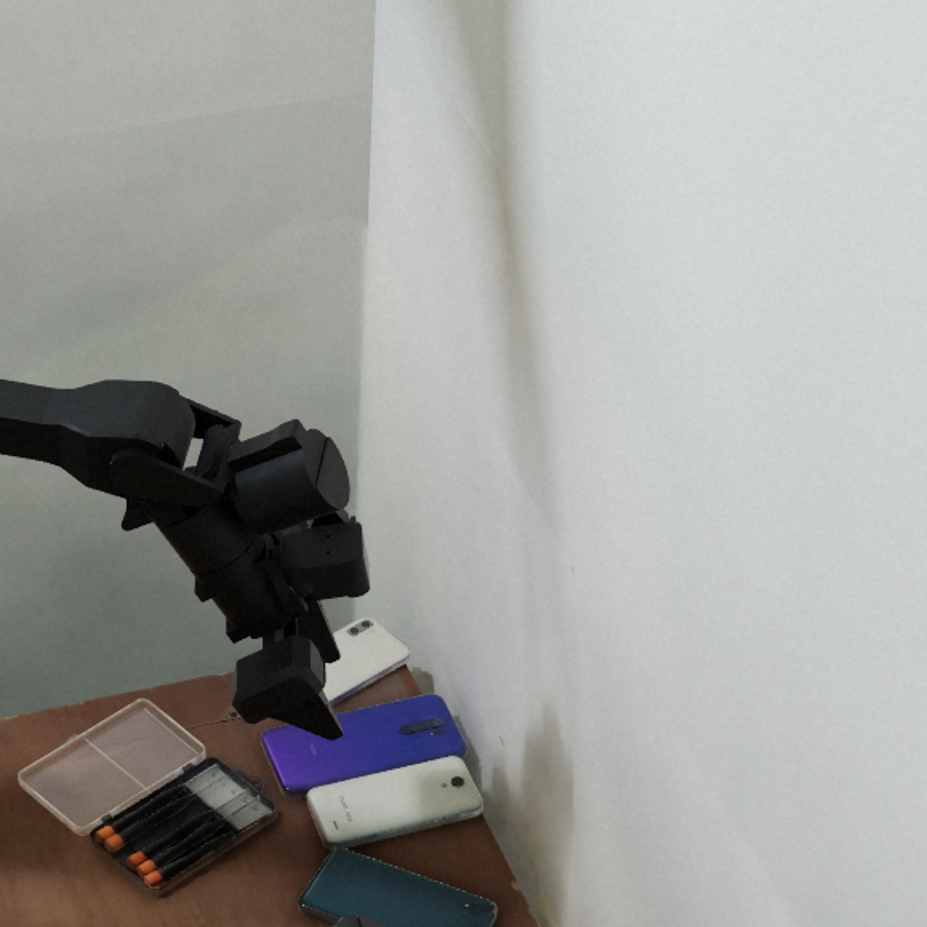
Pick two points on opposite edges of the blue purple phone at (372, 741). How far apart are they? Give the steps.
True size ≈ 16.1 cm
Endpoints: (270, 767), (454, 721)
Apparent size = √((454 - 270)² + (767 - 721)²) = 190 px
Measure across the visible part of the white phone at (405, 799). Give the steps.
True size ≈ 13.6 cm
Endpoints: (313, 821), (474, 784)
Apparent size = √((474 - 313)² + (821 - 784)²) = 165 px
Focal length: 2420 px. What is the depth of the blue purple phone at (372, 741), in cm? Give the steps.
Distance from the camera = focal length · true size / apparent size = 2420 · 16.1 / 190 = 205.1 cm
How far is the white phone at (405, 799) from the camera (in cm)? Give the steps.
Distance from the camera = focal length · true size / apparent size = 2420 · 13.6 / 165 = 199.5 cm
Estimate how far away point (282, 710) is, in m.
1.647
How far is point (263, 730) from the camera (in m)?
2.014
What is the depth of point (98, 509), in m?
2.125
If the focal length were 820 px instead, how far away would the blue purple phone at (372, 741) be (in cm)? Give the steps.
Distance from the camera = focal length · true size / apparent size = 820 · 16.1 / 190 = 69.5 cm
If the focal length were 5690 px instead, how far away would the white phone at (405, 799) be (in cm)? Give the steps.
Distance from the camera = focal length · true size / apparent size = 5690 · 13.6 / 165 = 469.0 cm
